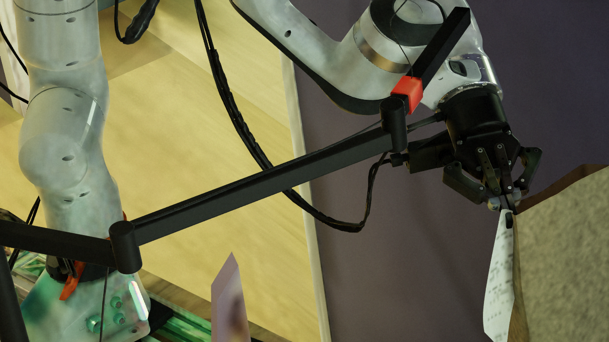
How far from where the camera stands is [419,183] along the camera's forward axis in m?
2.851

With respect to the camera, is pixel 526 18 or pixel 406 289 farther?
pixel 406 289

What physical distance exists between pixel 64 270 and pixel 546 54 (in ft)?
2.467

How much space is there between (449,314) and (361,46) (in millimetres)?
981

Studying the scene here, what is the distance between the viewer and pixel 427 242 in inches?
114.66

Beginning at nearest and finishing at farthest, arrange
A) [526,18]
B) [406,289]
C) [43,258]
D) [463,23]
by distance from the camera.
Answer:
[463,23] → [526,18] → [43,258] → [406,289]

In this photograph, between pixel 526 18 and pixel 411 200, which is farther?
pixel 411 200

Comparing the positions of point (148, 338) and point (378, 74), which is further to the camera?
point (148, 338)

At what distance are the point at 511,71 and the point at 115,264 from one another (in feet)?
2.969

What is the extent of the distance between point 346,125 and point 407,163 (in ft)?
2.754

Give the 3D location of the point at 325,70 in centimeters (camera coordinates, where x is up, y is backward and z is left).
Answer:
(13.1, -214.1, -2.7)

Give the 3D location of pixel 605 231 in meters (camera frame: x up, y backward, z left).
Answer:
(-0.075, -2.064, -0.375)

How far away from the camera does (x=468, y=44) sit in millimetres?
2105

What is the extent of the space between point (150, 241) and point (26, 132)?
0.518 meters

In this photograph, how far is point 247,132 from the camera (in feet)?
7.043

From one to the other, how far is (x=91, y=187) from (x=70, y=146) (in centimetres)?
10.8

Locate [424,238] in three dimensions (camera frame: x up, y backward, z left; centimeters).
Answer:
(-11.9, -291.8, -21.1)

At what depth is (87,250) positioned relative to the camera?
1771 millimetres

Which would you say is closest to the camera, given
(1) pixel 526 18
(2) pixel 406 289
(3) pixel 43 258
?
(1) pixel 526 18

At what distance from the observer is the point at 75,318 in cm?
236.4

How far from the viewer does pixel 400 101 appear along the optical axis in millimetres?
1832

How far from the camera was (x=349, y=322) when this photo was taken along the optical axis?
3.332 metres

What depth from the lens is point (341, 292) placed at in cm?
330.7
